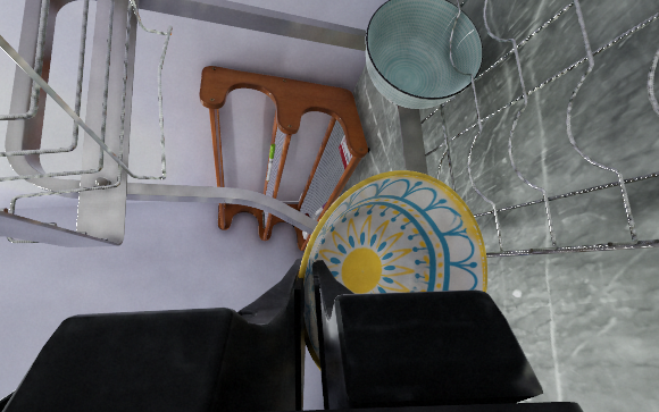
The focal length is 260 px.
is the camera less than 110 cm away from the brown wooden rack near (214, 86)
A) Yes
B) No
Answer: A
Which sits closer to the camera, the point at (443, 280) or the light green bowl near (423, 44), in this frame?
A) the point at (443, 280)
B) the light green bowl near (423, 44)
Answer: A
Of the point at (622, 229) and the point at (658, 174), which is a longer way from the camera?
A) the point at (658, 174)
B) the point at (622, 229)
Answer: B
